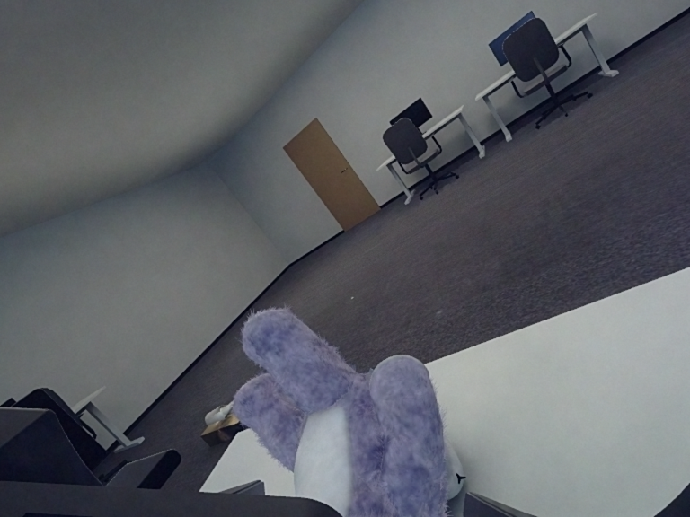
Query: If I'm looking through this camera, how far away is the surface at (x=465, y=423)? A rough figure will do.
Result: About 34 centimeters.
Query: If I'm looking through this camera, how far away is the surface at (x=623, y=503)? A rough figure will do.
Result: About 21 centimeters.
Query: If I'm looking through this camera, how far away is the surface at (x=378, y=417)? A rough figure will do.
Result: About 23 centimeters.
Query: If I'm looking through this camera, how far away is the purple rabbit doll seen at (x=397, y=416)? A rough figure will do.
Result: About 22 centimeters.
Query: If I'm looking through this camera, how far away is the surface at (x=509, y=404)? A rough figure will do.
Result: About 32 centimeters.
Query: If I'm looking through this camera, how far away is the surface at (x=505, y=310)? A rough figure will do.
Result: About 183 centimeters.
